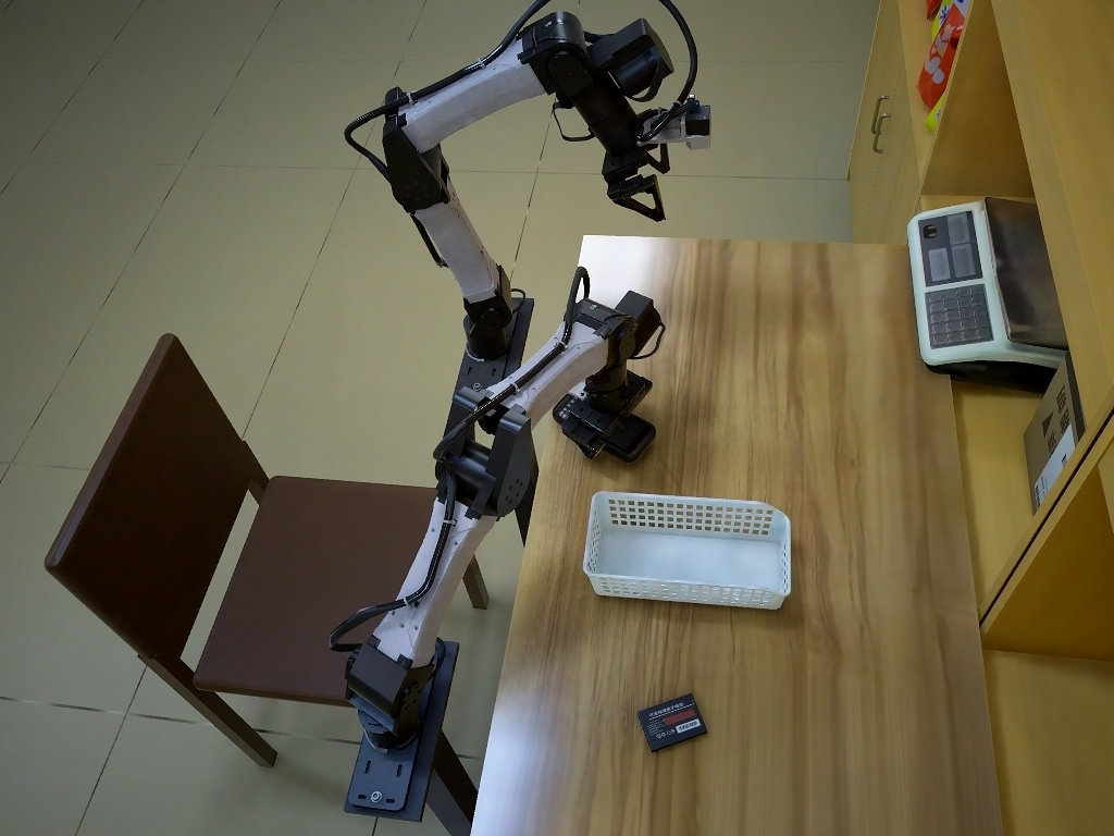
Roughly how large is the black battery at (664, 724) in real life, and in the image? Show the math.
Real span ≈ 7.1 cm
Opposite edges: (644, 732), (699, 712)
Span in the image = √((699 − 644)² + (732 − 712)²) = 59 px
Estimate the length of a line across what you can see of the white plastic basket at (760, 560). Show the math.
Real span ≈ 13.8 cm
Opposite edges: (684, 601), (693, 497)
Span in the image = √((693 − 684)² + (601 − 497)²) = 104 px
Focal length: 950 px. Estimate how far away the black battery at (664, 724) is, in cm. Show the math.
Depth = focal length × real span / span in the image = 950 × 7.1 / 59 = 114.3 cm
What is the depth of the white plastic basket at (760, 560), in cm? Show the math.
Depth = focal length × real span / span in the image = 950 × 13.8 / 104 = 126.1 cm
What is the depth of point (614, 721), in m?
1.170
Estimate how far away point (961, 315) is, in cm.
144.0
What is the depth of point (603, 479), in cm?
138.2
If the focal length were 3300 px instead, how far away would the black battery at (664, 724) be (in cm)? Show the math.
Depth = focal length × real span / span in the image = 3300 × 7.1 / 59 = 397.1 cm
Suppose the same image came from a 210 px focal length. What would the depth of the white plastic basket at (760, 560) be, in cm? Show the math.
Depth = focal length × real span / span in the image = 210 × 13.8 / 104 = 27.9 cm
